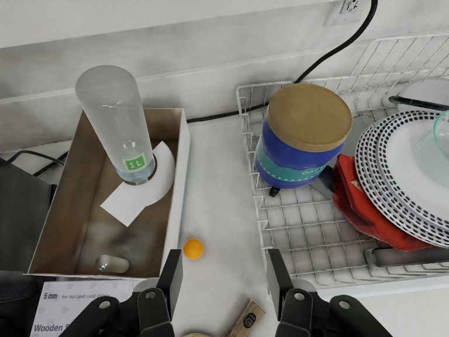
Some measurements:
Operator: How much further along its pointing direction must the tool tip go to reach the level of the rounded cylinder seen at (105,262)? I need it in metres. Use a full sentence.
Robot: Measured along the approach axis, the fingertips are short of the rounded cylinder seen at (105,262) by 0.215 metres.
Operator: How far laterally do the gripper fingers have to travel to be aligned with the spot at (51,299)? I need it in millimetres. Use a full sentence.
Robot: The lateral shift required before the jaws line up with the spot at (51,299) is 289 millimetres left.
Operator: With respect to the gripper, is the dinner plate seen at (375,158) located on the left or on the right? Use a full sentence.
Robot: To line up with the dinner plate seen at (375,158), the gripper must shift right.
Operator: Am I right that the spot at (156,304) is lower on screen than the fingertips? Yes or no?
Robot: Yes.
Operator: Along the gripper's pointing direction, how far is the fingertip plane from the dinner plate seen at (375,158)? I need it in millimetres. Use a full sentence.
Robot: For the fingertips to be even with the dinner plate seen at (375,158), the arm must advance 332 millimetres.
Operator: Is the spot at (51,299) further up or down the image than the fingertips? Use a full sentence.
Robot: The spot at (51,299) is further down in the image.
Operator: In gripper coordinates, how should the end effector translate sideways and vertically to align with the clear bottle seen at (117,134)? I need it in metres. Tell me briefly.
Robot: The gripper should go 0.138 metres left and 0.063 metres up.
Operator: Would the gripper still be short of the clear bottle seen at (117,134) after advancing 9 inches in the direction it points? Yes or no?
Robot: no
